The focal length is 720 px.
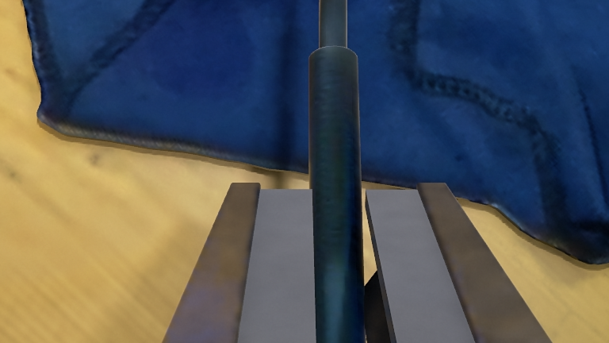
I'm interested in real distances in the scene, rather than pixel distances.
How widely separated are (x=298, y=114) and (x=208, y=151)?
0.021m

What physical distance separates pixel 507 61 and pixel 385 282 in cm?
9.8

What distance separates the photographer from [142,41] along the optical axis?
15.7cm

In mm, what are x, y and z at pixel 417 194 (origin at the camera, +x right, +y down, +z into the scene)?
(16, 3, 102)

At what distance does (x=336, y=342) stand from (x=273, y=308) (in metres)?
0.031

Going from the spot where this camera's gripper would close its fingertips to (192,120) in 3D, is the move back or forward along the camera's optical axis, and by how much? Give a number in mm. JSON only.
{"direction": "forward", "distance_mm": 50}

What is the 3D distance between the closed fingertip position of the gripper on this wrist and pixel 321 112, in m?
0.023

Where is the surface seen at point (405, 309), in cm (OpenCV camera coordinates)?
(1.0, 1.4, 7.4)

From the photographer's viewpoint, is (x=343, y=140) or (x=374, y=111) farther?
(x=374, y=111)

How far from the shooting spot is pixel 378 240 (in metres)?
0.089

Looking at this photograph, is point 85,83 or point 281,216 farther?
point 85,83

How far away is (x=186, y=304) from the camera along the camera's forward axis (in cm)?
7.3

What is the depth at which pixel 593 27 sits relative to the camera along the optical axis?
0.545ft

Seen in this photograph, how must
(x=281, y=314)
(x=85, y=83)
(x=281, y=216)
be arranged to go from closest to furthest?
(x=281, y=314) → (x=281, y=216) → (x=85, y=83)

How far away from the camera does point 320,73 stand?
116mm

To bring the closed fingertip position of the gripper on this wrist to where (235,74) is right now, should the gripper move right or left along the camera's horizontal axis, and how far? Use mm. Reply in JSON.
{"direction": "left", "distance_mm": 20}

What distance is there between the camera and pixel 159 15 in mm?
159

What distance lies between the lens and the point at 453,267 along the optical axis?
81 millimetres

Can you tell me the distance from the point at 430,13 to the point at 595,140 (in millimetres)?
46

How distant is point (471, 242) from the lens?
86mm

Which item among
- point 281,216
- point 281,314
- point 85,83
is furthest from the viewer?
point 85,83

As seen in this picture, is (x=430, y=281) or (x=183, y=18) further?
(x=183, y=18)

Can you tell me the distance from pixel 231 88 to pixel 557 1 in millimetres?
78

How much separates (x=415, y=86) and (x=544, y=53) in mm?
31

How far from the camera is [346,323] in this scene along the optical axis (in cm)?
10.3

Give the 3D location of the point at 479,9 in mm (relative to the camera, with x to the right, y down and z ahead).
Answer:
(40, -37, 164)

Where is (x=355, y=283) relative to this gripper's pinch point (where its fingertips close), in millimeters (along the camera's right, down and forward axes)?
(3, 4, 1)
